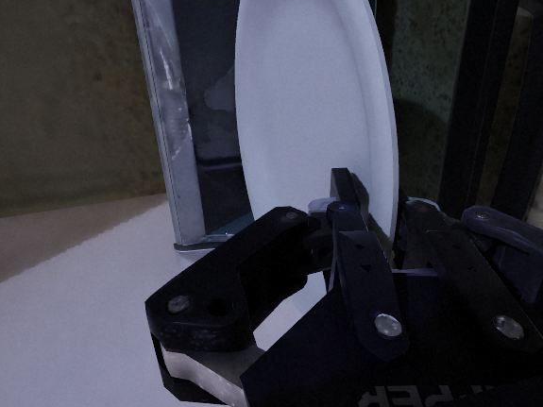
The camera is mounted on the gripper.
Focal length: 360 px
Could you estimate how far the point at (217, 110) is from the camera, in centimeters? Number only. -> 52.8
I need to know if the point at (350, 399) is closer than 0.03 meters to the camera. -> No.
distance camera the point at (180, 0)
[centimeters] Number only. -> 45.4
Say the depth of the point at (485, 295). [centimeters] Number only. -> 7.7
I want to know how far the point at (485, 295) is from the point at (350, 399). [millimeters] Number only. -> 39
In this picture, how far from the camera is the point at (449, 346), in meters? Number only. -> 0.072
